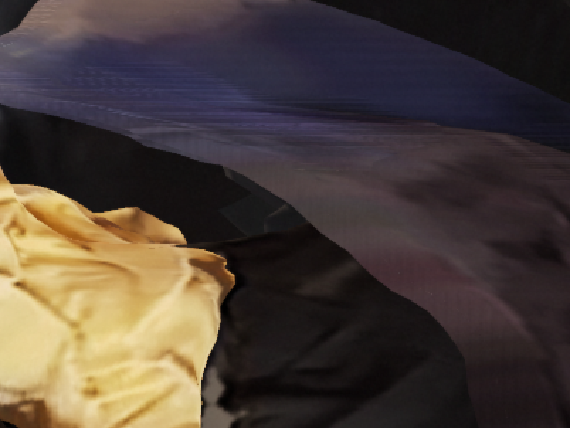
Judging by eye, point (372,34) is 82.8cm from the camera.
Point (353,400) and the dark garment at (227,54) sit about 24.3cm from each other.
As for the dark garment at (227,54) and point (494,141), the farther away is the dark garment at (227,54).
The distance from the camera to point (392,111) is 78.4cm.
In this image, point (234,220) is behind point (353,400) by roughly 31.1cm.
The depth of point (291,64) is 81.3cm.
